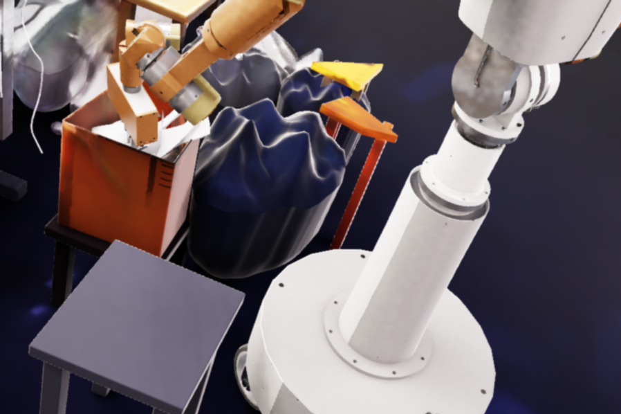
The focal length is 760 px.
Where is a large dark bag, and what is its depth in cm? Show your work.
Location: (239, 220)
Edges: (238, 278), (284, 117)
Apparent size = sqrt((284 - 238)^2 + (278 - 117)^2) = 167 px
Physical size: about 43.6 cm
Distance = focal length * physical size / apparent size = 760 * 43.6 / 167 = 198.4 cm
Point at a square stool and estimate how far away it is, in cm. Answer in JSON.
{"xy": [139, 343], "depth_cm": 134.6}
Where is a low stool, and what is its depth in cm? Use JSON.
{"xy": [66, 237], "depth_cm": 170.3}
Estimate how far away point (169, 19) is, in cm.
269.7
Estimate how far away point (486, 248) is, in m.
2.595
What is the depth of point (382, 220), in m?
2.531
